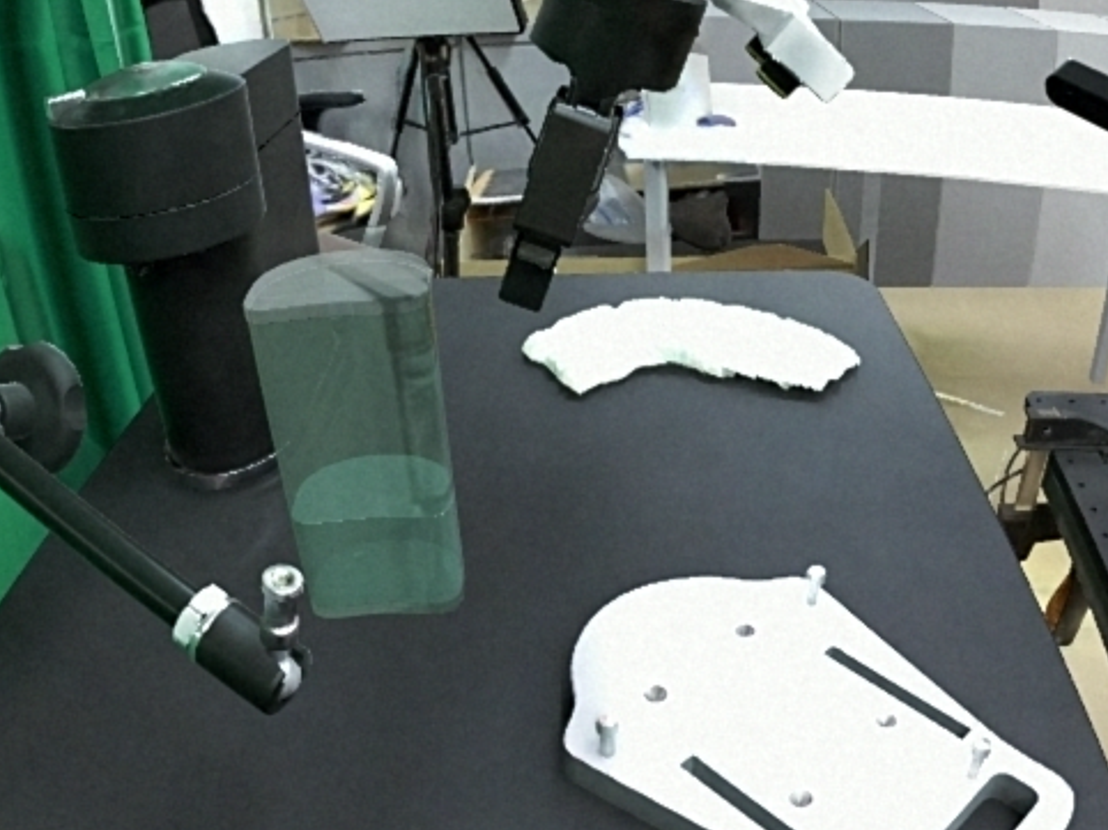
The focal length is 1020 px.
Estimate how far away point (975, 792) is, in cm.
42.9
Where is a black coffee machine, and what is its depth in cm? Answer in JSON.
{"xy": [194, 162], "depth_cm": 60.3}
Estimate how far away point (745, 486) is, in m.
0.707
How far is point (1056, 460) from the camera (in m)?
0.683
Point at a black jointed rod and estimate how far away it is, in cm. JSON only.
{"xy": [19, 454], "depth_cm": 42.1}
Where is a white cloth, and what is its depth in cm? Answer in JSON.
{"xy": [787, 350], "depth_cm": 84.0}
